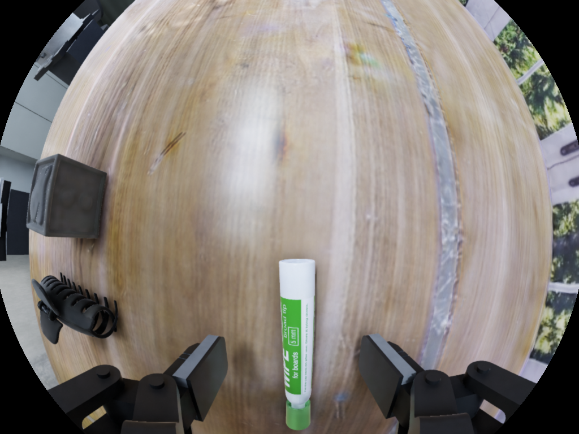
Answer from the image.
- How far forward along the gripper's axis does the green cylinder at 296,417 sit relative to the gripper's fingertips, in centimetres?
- About 1.3 centimetres
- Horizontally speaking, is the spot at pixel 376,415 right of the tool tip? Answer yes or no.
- Yes
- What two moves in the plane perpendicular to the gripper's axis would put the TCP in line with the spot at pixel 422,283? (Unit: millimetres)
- Right 84 millimetres, up 23 millimetres
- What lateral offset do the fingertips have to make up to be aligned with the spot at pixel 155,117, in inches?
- Left 4.2 inches
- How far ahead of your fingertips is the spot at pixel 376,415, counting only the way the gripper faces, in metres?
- About 0.029 metres
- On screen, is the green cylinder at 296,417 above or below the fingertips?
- Below
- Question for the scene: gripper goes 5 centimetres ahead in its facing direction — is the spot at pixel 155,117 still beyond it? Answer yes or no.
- No
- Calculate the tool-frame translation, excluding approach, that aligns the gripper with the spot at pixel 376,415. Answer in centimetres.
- Right 6.8 centimetres, down 9.3 centimetres
